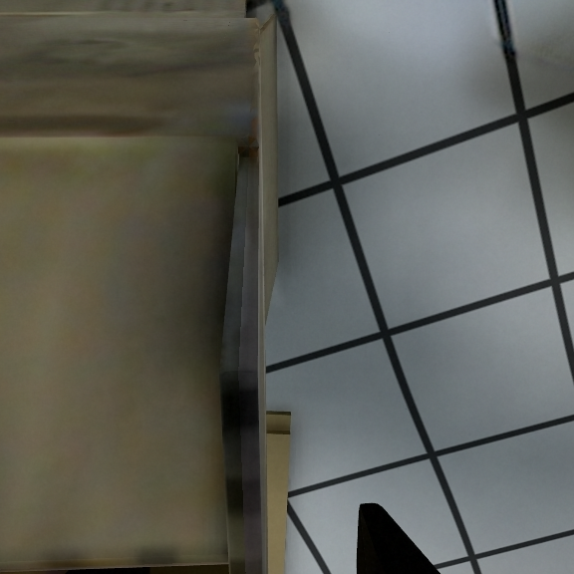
Right or left: which way to slide the gripper toward the point at (341, 317)? -> right
Give the horizontal offset in the image from the fingertips to the point at (317, 425). Use centimeters. -> 2.5 to the right
From the camera, how far is the point at (341, 317)? Use centimeters. -> 32.2
